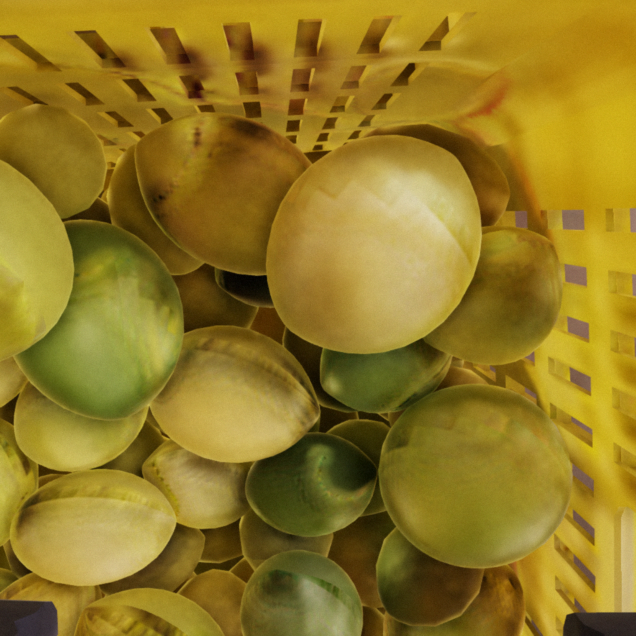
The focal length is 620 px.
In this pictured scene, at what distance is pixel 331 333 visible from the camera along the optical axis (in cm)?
15.4

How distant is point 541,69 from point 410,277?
3.06 inches

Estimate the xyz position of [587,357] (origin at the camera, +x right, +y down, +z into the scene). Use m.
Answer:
(0.081, 0.012, 0.186)

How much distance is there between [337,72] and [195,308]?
0.105 m

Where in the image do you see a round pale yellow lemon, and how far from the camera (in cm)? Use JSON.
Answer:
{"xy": [402, 249], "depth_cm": 14.1}

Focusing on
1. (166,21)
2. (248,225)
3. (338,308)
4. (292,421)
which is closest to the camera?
(166,21)

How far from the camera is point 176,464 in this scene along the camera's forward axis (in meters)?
0.237

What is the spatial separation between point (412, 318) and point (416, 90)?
91 millimetres

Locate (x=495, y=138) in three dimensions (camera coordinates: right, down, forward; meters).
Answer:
(0.067, -0.067, 0.231)

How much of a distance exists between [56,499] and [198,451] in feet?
0.176

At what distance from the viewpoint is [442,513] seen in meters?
0.178

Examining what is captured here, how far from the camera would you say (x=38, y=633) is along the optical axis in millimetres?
79

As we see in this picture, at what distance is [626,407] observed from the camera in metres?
0.180

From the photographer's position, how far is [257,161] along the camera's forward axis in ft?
0.576

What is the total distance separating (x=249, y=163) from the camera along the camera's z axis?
0.573 ft

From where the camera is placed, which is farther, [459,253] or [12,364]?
[12,364]

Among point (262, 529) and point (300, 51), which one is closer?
point (300, 51)

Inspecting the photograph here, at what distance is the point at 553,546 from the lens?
0.741 feet
